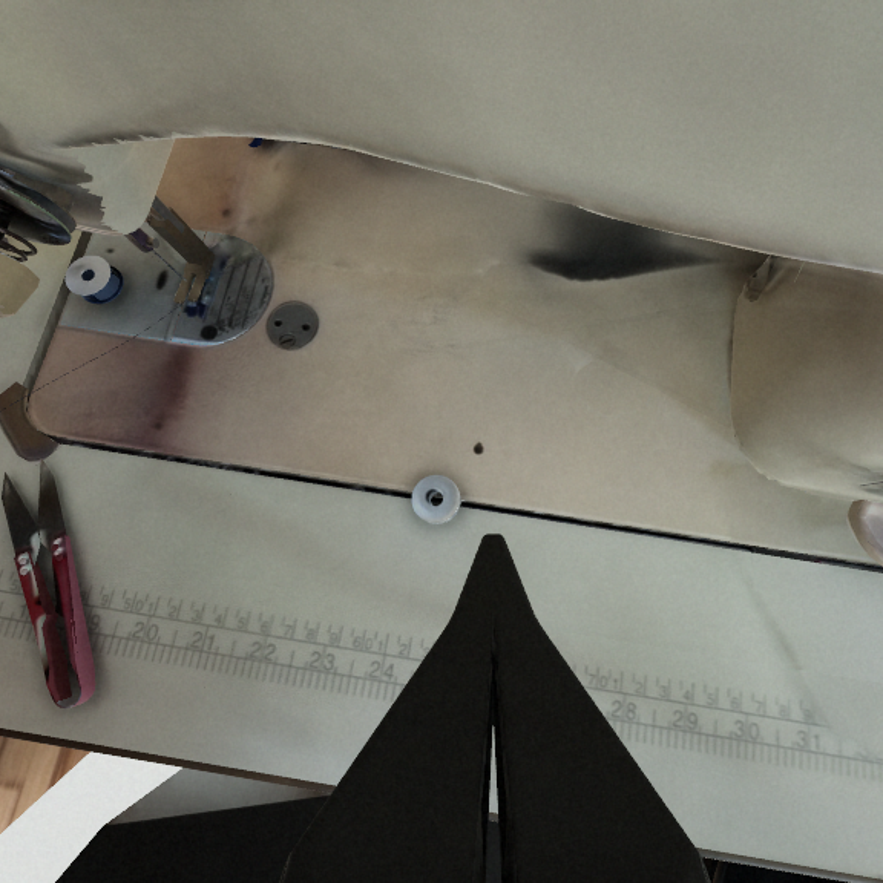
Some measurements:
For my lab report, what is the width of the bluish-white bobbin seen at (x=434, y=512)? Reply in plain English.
From the image, the width of the bluish-white bobbin seen at (x=434, y=512) is estimated at 2.1 centimeters.
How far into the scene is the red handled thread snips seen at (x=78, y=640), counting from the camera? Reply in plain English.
The distance from the camera to the red handled thread snips seen at (x=78, y=640) comes out to 19.6 centimeters.
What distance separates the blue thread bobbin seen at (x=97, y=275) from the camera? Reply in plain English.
The distance from the camera to the blue thread bobbin seen at (x=97, y=275) comes out to 22.8 centimeters.
